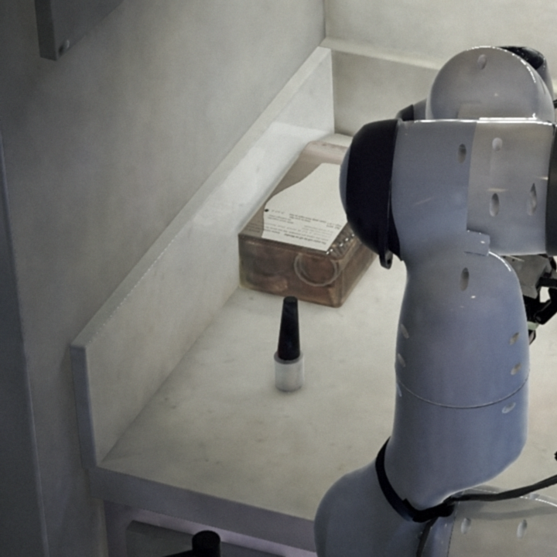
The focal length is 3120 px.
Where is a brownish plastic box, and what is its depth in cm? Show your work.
Location: (347, 273)
Endpoints: (239, 272), (364, 274)
Apparent size = sqrt((364 - 239)^2 + (274 - 272)^2) = 125 px
Physical size ≈ 13.9 cm
Depth = focal length * physical size / apparent size = 3120 * 13.9 / 125 = 346.9 cm
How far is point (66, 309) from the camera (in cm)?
310.1
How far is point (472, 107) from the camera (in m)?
2.573
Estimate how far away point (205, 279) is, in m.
3.376
